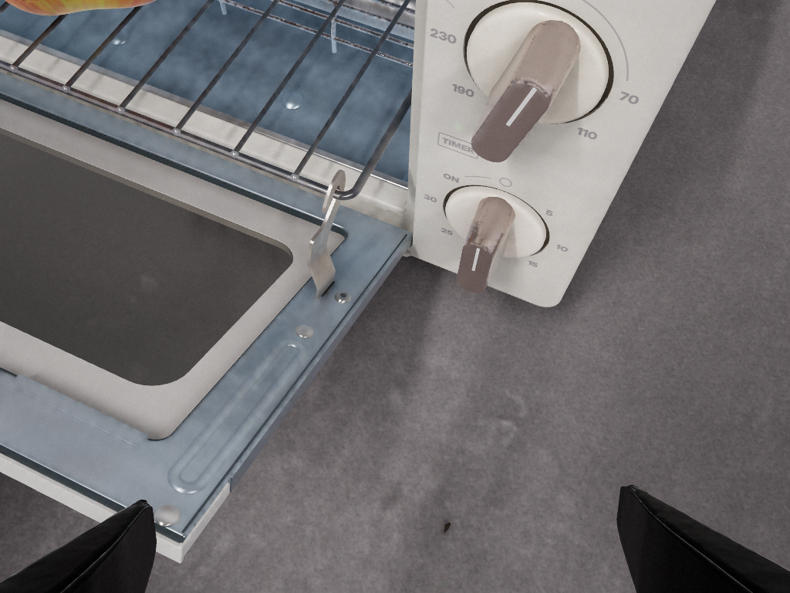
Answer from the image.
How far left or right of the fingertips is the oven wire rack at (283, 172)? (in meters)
That's 0.037 meters left.

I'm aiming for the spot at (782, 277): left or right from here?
That's right.

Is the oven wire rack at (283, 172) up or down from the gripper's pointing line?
Shift up.

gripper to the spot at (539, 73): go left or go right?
Hmm, right.

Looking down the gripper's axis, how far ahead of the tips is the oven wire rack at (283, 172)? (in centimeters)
Roughly 12.9 centimeters ahead of the tips.

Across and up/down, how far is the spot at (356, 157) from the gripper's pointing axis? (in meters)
Move the gripper 0.016 meters left and 0.045 meters up.

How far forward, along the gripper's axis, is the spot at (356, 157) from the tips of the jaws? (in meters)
The spot at (356, 157): 0.221 meters.

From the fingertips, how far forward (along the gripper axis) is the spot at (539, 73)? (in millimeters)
The spot at (539, 73) is 57 millimeters ahead.

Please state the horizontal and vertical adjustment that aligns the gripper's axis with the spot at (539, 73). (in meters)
In the gripper frame, pointing the fingers straight at the spot at (539, 73) calls for a shift of 0.032 meters right and 0.077 meters up.

